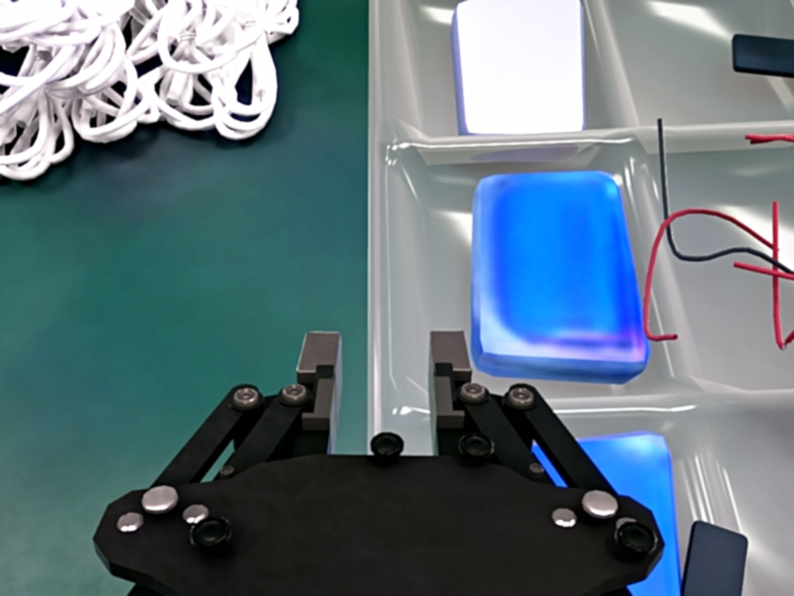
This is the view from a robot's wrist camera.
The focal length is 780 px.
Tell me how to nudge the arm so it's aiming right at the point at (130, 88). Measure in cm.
In the plane at right angles to the fingers, the tool must move to align with the point at (130, 88) by 9 cm left and 3 cm up.

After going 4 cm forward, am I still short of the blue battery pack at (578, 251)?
Yes.

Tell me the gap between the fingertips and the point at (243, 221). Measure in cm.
The separation between the fingertips and the point at (243, 221) measures 12 cm.

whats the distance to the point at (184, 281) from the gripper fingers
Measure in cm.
Straight-line range from the fingertips to the point at (184, 281): 11 cm.

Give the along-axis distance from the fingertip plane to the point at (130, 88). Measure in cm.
The axial distance from the jaws to the point at (130, 88) is 13 cm.

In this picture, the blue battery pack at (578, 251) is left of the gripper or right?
To center on the blue battery pack at (578, 251), the arm must translate right.

